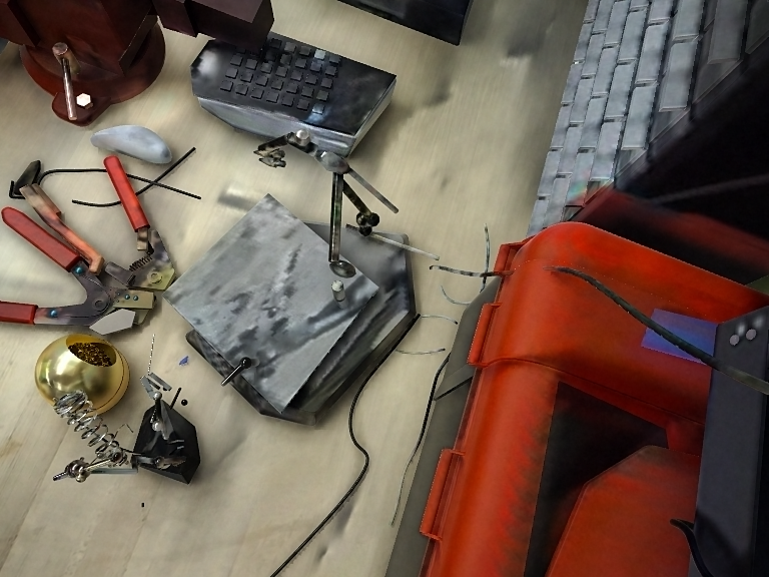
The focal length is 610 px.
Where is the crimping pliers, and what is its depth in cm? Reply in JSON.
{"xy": [154, 276], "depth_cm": 57.7}
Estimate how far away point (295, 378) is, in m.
0.540
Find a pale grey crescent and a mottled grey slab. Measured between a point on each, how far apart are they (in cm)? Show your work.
Pale grey crescent: at (142, 139), depth ≈ 59.4 cm
Mottled grey slab: at (269, 257), depth ≈ 57.0 cm
Gap in the image plane ≈ 17.3 cm
Depth gap = 59.4 − 57.0 = 2.4 cm
Total distance = √(gap in the image plane² + depth gap²) = √(17.3² + 2.4²) = 17.5 cm
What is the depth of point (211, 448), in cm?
54.7
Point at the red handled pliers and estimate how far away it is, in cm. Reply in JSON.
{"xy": [118, 313], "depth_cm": 55.8}
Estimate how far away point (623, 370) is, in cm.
39.8
